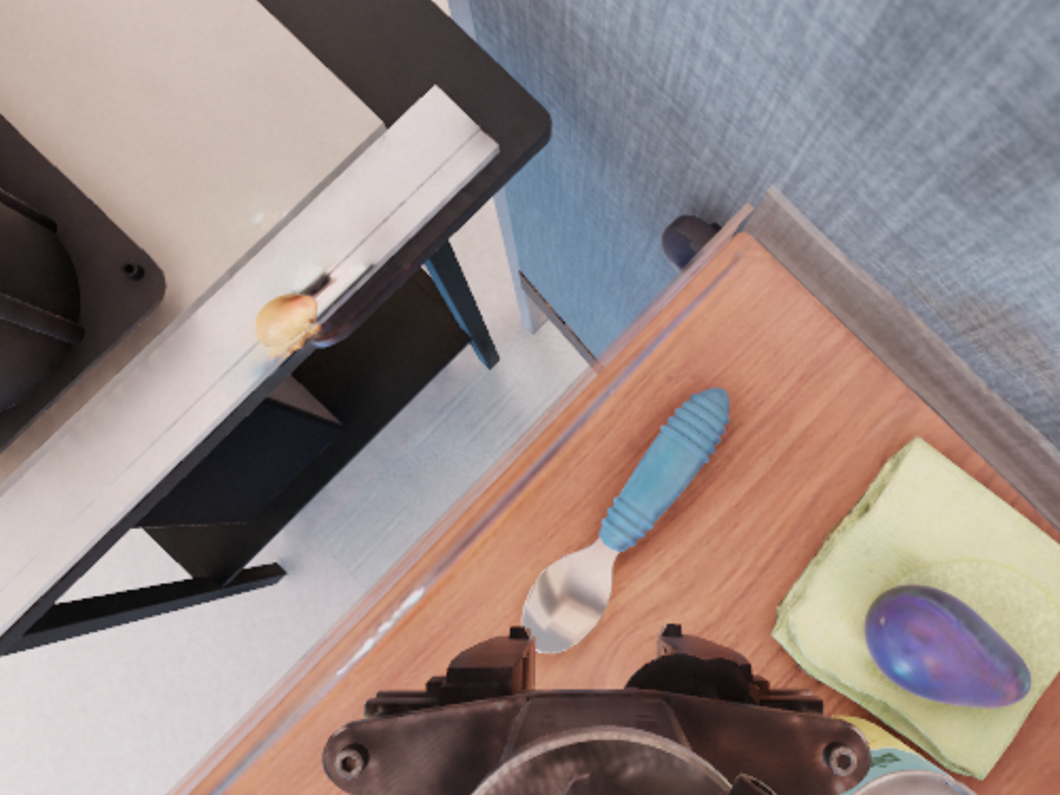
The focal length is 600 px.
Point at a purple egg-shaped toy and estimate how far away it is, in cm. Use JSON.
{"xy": [896, 626], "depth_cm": 22.1}
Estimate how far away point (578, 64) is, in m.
0.293
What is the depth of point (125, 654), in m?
0.901
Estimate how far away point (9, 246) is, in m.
0.200
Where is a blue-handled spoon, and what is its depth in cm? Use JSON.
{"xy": [684, 447], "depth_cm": 24.6}
